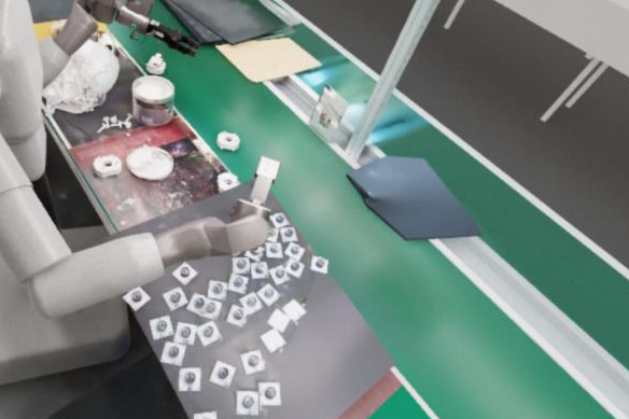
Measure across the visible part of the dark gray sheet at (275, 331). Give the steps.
Real size ≈ 45.1 cm
Endpoints: (179, 401), (339, 285)
Size in pixels = √((339 − 179)² + (401 − 285)²) = 198 px
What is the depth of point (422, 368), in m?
0.981
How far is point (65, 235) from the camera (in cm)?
155.1
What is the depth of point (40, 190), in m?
1.027
